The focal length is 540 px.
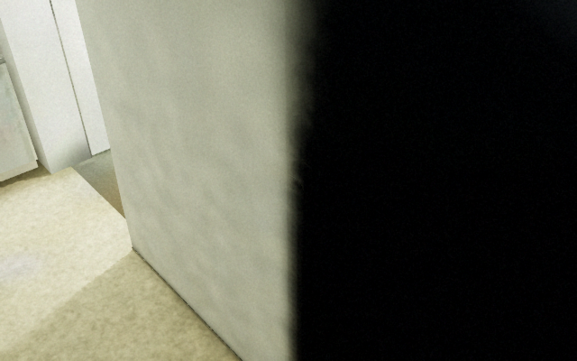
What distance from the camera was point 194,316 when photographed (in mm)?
2884

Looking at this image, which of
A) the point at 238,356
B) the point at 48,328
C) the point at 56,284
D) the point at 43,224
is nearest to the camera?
the point at 238,356

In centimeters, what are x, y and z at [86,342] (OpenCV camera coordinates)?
(-102.6, 82.0, 275.4)

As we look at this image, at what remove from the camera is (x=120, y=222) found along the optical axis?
3.504 m

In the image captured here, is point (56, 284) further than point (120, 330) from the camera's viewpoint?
Yes

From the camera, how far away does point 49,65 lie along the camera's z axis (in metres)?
3.580

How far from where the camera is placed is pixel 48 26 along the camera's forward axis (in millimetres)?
3467

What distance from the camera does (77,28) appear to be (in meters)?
3.601

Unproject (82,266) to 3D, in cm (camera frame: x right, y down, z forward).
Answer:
(-120.8, 50.5, 318.6)

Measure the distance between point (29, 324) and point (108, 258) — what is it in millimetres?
564

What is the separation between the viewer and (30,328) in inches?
111.23

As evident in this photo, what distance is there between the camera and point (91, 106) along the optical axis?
3.918m

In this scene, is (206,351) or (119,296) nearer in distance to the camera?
(206,351)

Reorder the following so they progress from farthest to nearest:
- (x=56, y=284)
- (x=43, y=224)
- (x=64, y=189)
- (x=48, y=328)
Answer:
(x=64, y=189), (x=43, y=224), (x=56, y=284), (x=48, y=328)

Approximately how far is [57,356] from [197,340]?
0.691 m

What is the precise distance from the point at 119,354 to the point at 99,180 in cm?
153.8

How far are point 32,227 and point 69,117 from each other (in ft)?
2.753

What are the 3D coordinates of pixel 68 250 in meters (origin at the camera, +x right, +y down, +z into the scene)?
(-1.338, 0.424, 3.298)

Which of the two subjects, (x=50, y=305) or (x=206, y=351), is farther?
(x=50, y=305)

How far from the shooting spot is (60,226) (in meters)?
3.480

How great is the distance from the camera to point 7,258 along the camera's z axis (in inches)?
127.77

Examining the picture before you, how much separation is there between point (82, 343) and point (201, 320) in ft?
1.973

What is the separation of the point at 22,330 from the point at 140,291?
2.014ft
